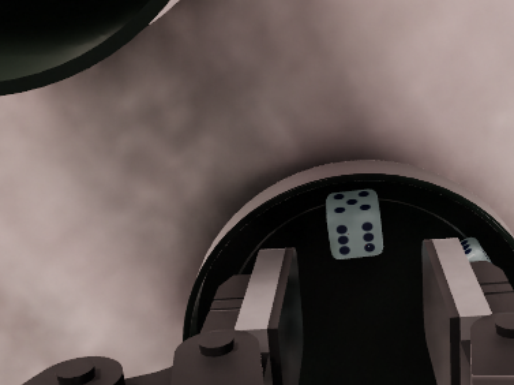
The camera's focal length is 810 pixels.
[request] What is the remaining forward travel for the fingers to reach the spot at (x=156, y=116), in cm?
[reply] 3.6 cm.
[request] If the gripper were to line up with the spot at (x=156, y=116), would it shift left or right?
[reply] Left.
